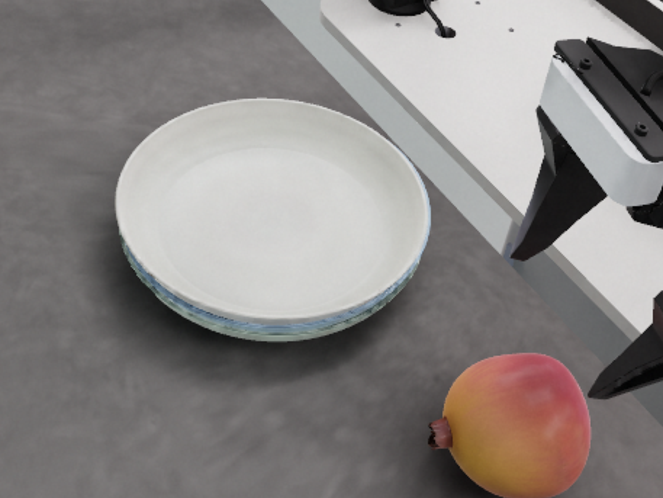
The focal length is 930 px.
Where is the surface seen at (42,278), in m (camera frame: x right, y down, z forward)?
(-0.181, 0.018, 0.584)

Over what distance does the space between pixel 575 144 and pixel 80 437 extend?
313mm

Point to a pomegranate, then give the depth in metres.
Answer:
(534, 405), 0.463 metres

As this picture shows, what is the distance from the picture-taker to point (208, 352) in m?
0.557

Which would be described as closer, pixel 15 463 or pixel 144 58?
pixel 15 463

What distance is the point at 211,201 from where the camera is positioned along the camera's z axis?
2.013ft

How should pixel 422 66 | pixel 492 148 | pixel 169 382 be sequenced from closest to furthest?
1. pixel 169 382
2. pixel 492 148
3. pixel 422 66

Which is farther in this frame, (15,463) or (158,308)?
(158,308)

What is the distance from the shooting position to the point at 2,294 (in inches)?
22.56

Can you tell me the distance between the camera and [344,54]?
2.060m

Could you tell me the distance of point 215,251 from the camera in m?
0.584

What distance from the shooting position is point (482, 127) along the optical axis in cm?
73.1

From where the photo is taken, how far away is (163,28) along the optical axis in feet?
2.555

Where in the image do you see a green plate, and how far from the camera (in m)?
[301,334], 0.537 m

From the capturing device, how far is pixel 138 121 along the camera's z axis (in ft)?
2.279

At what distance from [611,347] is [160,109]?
1.539 ft

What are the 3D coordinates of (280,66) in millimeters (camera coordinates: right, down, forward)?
(-42, -150, 758)

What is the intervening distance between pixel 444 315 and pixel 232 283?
13.7cm

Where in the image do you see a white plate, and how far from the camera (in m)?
[211,215], 0.605 m

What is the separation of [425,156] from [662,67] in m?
1.486
